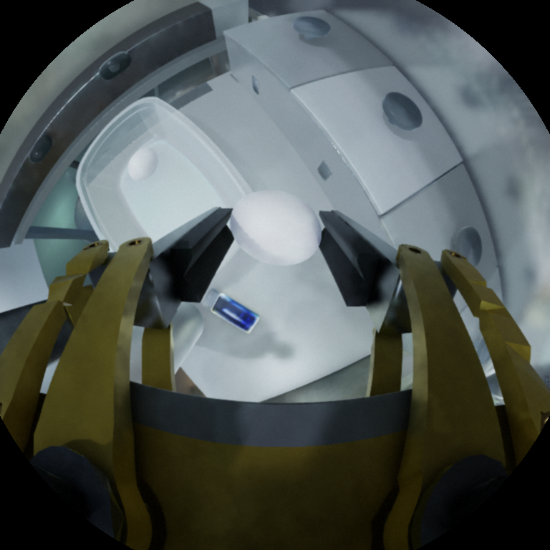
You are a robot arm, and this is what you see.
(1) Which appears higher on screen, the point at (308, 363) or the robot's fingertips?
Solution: In the image, the robot's fingertips appear higher than the point at (308, 363).
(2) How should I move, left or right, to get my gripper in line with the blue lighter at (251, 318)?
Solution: The blue lighter at (251, 318)? left.
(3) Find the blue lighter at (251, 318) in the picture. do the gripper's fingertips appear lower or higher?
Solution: In the picture, the gripper's fingertips appear higher than the blue lighter at (251, 318).
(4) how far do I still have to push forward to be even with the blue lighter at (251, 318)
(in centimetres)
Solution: Approx. 8.4 centimetres.
